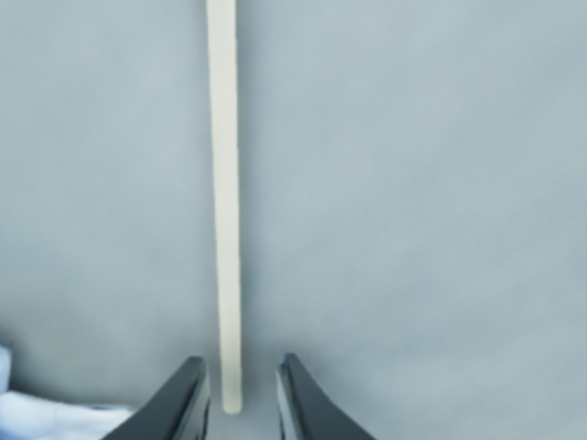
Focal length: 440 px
Query: Tell me how far into the scene the wooden stick seen at (222, 179) sits, measured from the camera. Measure in cm. No need to be exact.
Result: 11
Query: how far away is point (232, 432) from the camera in this shot
Measure in cm. No need to be exact.
Result: 14
Query: how far away is point (284, 253) from the camera in this shot
Measure in cm. No need to be exact.
Result: 12
